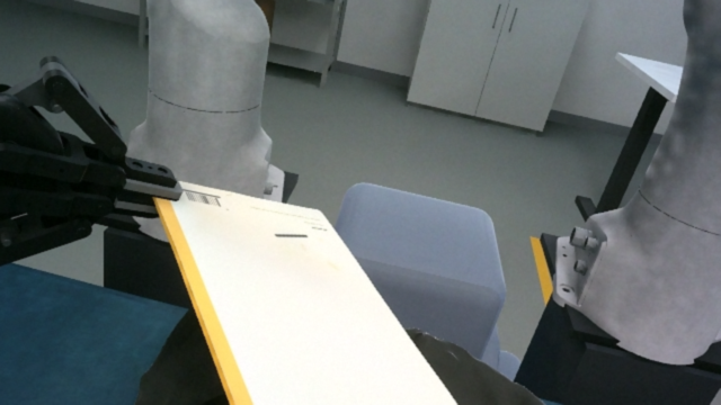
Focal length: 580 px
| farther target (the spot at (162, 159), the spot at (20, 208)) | the spot at (162, 159) |
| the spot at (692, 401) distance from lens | 23.4 inches |
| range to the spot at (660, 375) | 23.1 inches |
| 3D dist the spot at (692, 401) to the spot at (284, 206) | 18.4 inches |
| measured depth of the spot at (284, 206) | 17.5 inches |
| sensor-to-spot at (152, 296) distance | 24.4 inches |
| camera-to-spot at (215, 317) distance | 11.6 inches |
